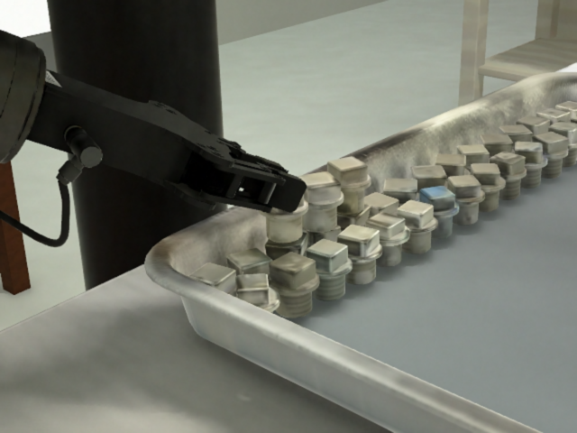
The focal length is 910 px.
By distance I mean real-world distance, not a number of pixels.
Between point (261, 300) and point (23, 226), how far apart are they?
118 mm

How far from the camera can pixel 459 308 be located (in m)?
0.478

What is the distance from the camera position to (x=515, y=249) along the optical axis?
53.8 cm

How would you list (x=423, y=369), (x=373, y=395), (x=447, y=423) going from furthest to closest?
1. (x=423, y=369)
2. (x=373, y=395)
3. (x=447, y=423)

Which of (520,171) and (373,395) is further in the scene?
(520,171)

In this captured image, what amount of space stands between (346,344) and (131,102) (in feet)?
0.522

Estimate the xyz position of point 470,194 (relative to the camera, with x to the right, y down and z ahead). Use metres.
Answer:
(0.112, -0.014, 0.562)

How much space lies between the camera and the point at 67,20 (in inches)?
26.34

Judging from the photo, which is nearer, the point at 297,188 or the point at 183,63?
the point at 297,188

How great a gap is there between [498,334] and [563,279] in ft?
0.232

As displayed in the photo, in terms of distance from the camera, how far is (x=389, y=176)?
583 mm

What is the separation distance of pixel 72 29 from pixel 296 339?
38.4cm

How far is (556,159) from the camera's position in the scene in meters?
0.631

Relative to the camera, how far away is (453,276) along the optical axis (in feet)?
1.678

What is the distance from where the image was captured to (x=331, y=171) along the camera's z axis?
0.520 metres

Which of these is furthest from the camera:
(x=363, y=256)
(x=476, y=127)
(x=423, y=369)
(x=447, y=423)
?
(x=476, y=127)

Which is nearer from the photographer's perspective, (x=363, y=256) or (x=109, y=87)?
(x=363, y=256)

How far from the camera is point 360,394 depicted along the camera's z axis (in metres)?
0.383

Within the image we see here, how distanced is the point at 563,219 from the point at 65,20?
14.98 inches

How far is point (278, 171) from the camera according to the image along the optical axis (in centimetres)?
46.3

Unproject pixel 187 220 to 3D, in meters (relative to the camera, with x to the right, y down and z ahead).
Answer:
(-0.082, 0.003, 0.732)

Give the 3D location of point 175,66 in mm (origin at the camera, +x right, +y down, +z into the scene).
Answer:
(-85, -112, 680)

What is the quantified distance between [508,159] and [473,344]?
0.188 m
